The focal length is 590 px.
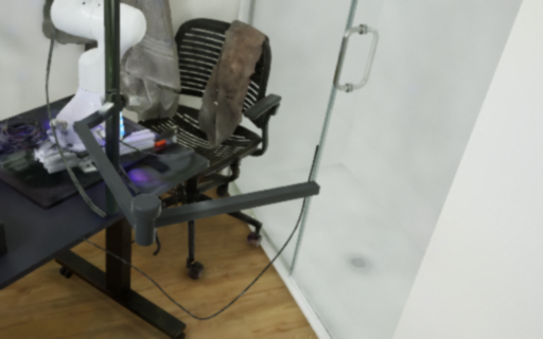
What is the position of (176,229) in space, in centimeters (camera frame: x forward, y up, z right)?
(268.3, -27.1, -43.0)

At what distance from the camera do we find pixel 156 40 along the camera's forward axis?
2.295 metres

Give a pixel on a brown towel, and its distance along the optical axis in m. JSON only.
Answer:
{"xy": [232, 73], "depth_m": 2.422}

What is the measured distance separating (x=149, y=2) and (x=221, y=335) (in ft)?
4.192

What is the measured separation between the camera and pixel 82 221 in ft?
4.894

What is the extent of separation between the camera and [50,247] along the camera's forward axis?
1.398 metres

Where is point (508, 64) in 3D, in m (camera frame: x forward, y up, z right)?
(1.146, 0.204, 0.459)

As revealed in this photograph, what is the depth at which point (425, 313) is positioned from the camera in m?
1.460

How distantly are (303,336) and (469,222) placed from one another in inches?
45.35

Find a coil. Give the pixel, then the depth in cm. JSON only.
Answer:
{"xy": [6, 145], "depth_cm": 159.3}

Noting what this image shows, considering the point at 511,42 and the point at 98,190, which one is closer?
the point at 511,42

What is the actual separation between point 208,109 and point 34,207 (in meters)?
1.121

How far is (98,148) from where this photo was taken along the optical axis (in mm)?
1230

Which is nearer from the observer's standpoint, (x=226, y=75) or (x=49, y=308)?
(x=49, y=308)

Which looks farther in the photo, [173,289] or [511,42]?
[173,289]

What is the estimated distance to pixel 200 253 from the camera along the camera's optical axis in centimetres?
257.2

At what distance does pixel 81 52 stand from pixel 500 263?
1.830 m

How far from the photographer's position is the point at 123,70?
7.538 feet

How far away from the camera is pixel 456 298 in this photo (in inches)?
53.29
